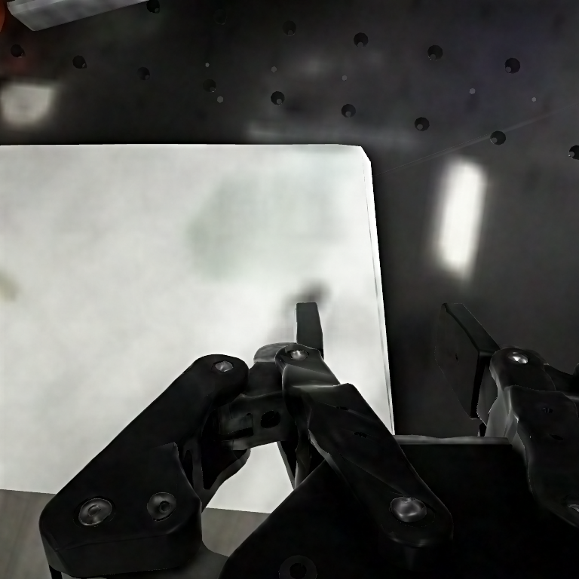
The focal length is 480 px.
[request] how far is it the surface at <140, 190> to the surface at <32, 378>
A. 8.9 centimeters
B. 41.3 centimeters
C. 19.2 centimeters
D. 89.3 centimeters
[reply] A
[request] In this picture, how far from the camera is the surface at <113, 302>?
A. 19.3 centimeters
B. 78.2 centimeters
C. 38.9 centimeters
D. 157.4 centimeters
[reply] A
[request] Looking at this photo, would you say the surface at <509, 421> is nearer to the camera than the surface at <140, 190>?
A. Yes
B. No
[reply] A
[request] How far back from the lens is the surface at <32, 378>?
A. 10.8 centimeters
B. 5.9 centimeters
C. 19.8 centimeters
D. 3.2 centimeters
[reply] C
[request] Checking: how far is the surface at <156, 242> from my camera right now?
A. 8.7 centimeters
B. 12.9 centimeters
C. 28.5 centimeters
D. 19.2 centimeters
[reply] D
